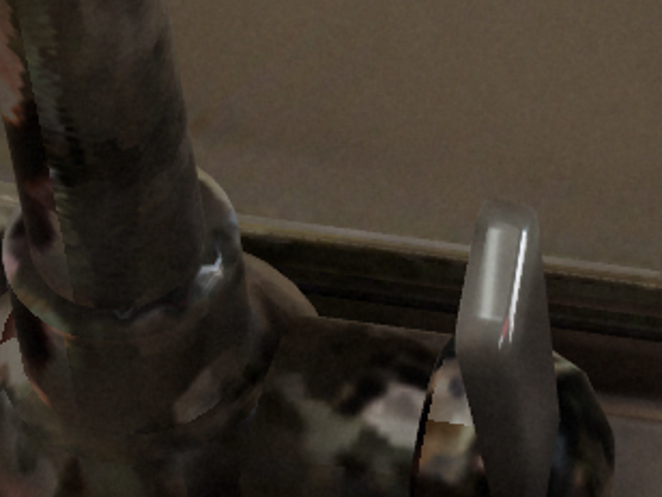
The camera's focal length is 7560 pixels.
Tell me the distance from the viewpoint to the spot at column 87, row 332.
A) 57.3 cm B) 82.0 cm
Answer:
B
Tell me the distance from the viewpoint to the spot at column 41, row 235.
A) 159.1 cm B) 81.3 cm
Answer:
B
Tell me the distance from the viewpoint to the spot at column 390, row 476.
A) 32.4 cm B) 51.9 cm C) 83.3 cm
Answer:
C
Tell me the distance from the viewpoint to the spot at column 132, row 452.
A) 52.5 cm B) 83.4 cm C) 132.2 cm D) 33.1 cm
Answer:
B
